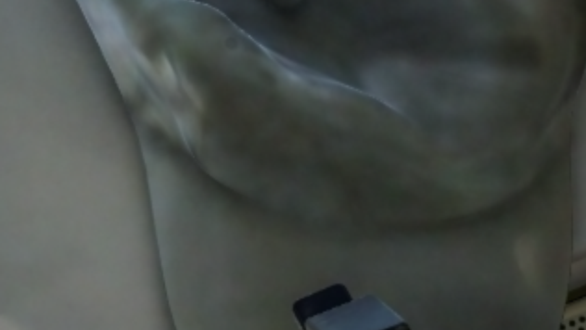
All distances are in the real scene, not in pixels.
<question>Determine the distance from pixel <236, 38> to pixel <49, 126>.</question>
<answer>It comes to 100 mm.</answer>
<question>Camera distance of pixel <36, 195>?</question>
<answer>Roughly 1149 mm from the viewpoint.</answer>
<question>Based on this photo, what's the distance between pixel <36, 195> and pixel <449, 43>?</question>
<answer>About 178 mm.</answer>
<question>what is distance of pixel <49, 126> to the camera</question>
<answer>It's 1156 mm away.</answer>
